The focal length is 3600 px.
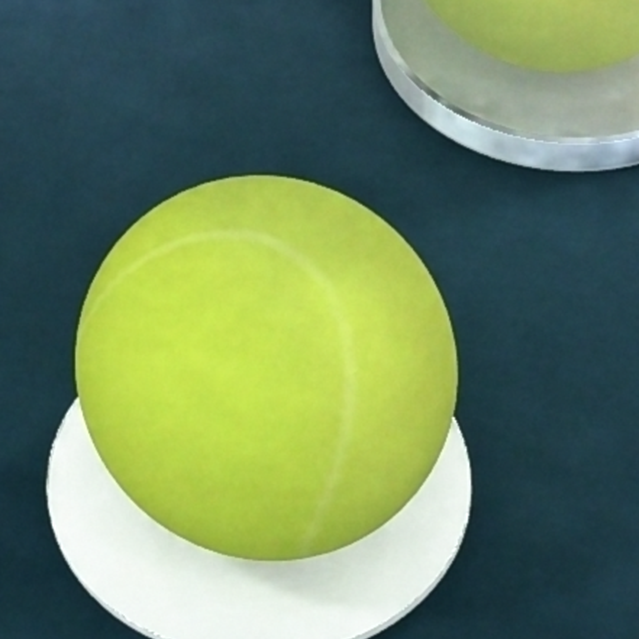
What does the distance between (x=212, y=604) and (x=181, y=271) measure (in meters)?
0.07

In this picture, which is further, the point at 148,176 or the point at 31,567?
the point at 148,176

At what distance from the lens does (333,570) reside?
60.4 cm

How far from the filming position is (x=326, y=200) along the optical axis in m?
0.58

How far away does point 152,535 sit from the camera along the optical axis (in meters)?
0.61

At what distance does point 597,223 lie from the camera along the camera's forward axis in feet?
2.15

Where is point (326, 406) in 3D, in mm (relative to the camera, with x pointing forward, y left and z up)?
(559, -1, -13)

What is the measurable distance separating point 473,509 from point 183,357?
78mm

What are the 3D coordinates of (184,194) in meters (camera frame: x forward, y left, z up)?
(0.583, 0.022, 0.020)

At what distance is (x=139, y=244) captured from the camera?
1.886 feet

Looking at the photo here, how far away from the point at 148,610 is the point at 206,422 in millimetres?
52

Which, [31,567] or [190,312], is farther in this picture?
[31,567]

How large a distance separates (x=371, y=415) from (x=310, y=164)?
4.38 inches

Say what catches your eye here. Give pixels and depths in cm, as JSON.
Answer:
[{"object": "tennis ball", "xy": [236, 370], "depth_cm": 55.7}]

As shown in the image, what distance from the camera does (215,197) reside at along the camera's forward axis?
1.889ft

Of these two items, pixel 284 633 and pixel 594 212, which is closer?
pixel 284 633

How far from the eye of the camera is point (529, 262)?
2.134 ft

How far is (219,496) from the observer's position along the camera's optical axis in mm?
566
